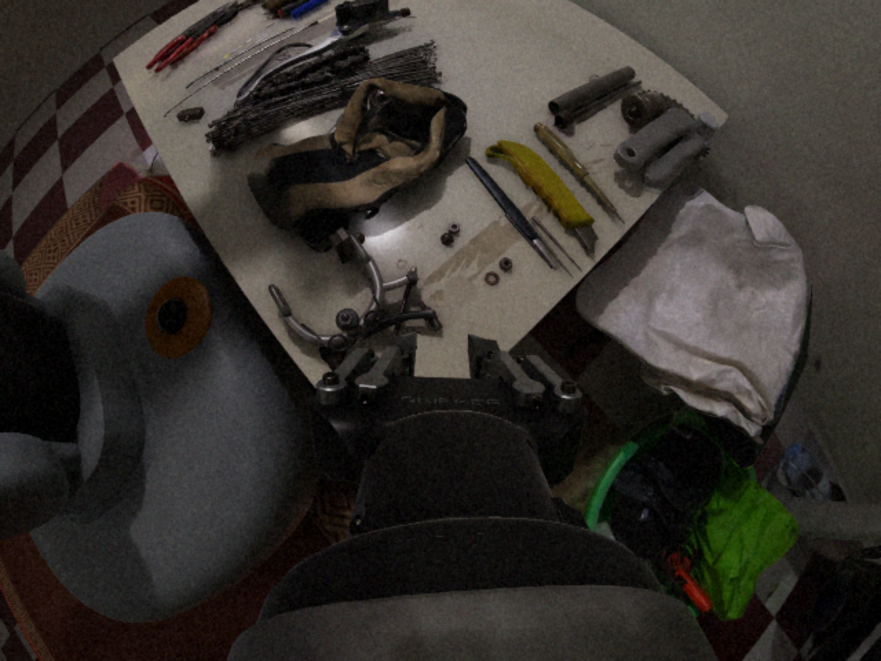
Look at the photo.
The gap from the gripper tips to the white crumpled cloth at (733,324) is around 41.3 cm.
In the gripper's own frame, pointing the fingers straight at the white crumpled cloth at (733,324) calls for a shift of 38.4 cm to the right and 3.1 cm down.
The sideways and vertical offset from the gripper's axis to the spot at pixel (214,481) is 22.7 cm to the left and 16.3 cm down.
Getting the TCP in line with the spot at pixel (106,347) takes 35.6 cm to the left and 3.0 cm down.
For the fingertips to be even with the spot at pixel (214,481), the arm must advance 4.0 cm.
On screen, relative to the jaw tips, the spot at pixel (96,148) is higher.
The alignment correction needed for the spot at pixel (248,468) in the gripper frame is 19.1 cm to the left and 15.5 cm down.
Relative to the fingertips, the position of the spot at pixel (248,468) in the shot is lower.
